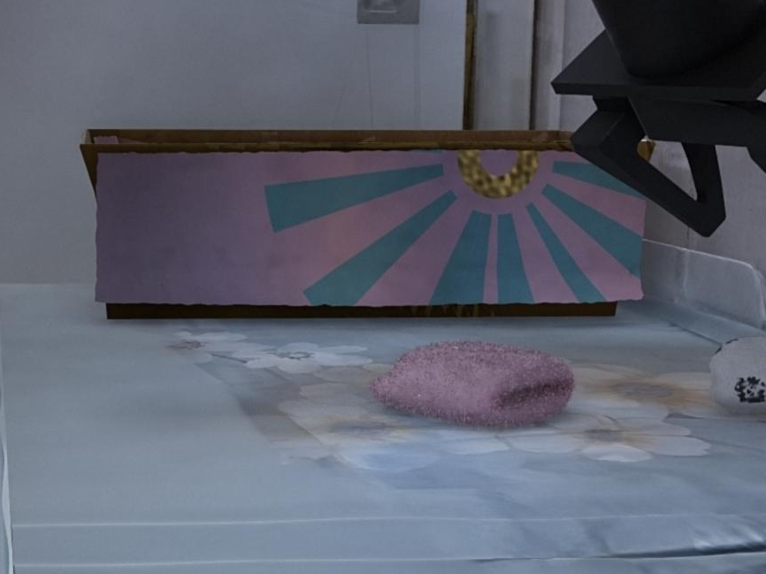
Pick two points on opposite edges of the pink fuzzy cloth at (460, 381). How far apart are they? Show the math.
Real size ≈ 7.8 cm
Endpoints: (384, 372), (572, 395)
Size in pixels = √((572 − 384)² + (395 − 372)²) = 189 px
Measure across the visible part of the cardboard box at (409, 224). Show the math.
Real size ≈ 31.6 cm
Endpoints: (97, 224), (643, 224)
Size in pixels = 643 − 97 = 546 px
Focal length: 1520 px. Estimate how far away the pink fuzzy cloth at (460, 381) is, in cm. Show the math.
Distance from the camera = focal length × real size / size in pixels = 1520 × 7.8 / 189 = 62.7 cm
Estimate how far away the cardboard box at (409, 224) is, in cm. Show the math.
Distance from the camera = focal length × real size / size in pixels = 1520 × 31.6 / 546 = 88.0 cm
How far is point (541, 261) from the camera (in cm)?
88.0
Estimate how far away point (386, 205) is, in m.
0.86
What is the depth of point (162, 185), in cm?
84.3
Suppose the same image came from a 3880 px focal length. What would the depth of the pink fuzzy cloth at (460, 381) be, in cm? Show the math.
Distance from the camera = focal length × real size / size in pixels = 3880 × 7.8 / 189 = 160.1 cm
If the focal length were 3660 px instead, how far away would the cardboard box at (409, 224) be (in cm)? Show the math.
Distance from the camera = focal length × real size / size in pixels = 3660 × 31.6 / 546 = 211.8 cm
